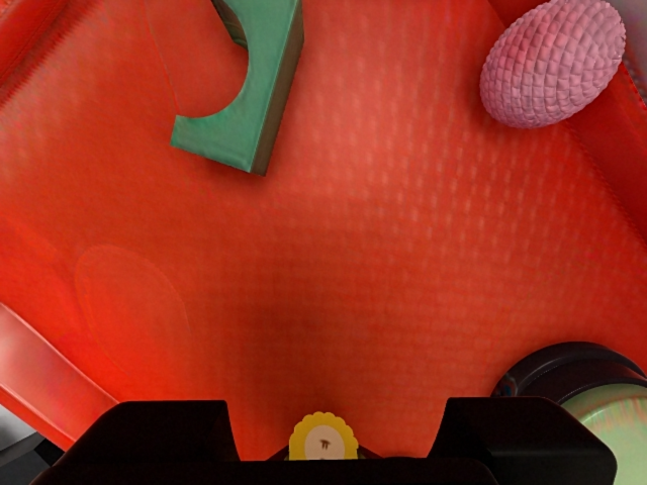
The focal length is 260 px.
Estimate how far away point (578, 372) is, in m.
0.127
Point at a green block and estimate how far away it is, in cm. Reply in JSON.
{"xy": [232, 146], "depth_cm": 8.9}
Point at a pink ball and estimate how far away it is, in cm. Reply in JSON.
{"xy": [558, 76], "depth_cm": 8.4}
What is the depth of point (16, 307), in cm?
12.8
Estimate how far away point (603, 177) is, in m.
0.126
